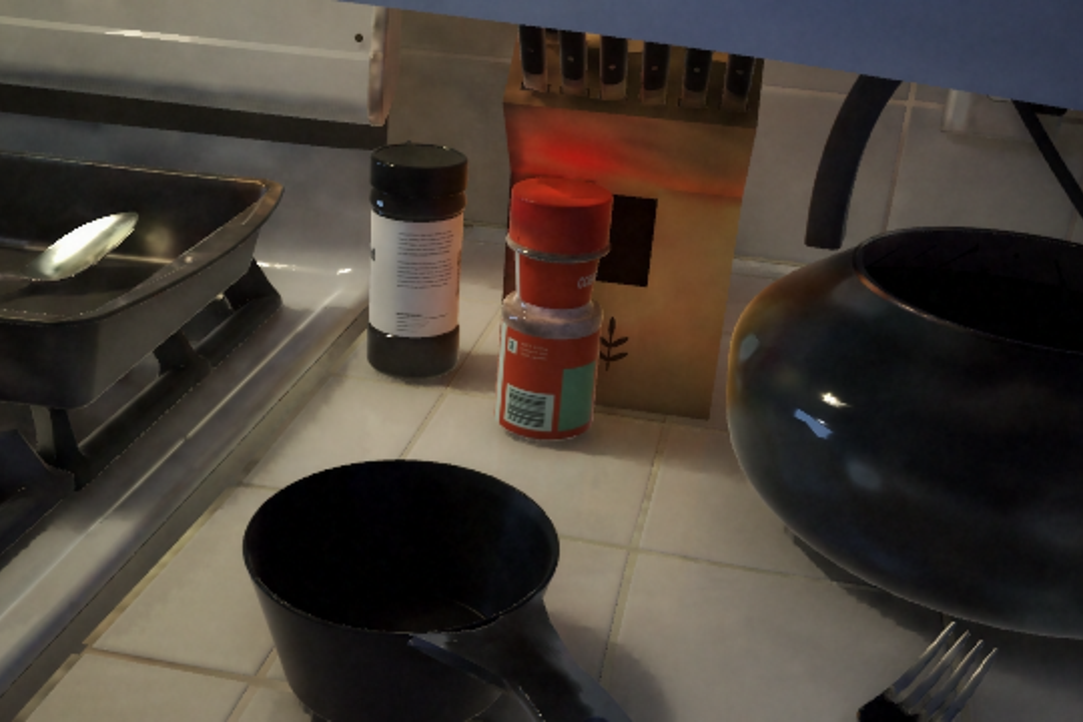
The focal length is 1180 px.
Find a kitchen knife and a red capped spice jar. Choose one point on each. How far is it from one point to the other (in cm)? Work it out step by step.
Kitchen knife: at (737, 91), depth ≈ 45.1 cm
Red capped spice jar: at (532, 315), depth ≈ 50.3 cm
Gap across the image ≈ 11.5 cm
Depth gap = 50.3 − 45.1 = 5.2 cm
Total distance = √(gap across the image² + depth gap²) = √(11.5² + 5.2²) = 12.6 cm
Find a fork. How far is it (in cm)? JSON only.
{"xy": [881, 712], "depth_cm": 37.1}
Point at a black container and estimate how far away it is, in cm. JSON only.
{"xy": [337, 550], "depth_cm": 40.1}
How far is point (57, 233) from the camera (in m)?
0.64
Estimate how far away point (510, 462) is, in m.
0.51
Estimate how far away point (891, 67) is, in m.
0.36
